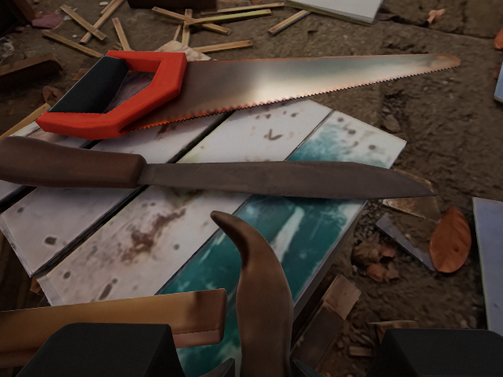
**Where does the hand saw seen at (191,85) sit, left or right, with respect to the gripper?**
It's left for the hand saw seen at (191,85).

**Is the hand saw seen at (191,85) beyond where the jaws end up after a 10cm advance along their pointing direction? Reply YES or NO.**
YES

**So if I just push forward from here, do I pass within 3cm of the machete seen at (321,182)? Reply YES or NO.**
NO

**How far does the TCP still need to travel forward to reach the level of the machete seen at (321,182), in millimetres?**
The machete seen at (321,182): 113mm.

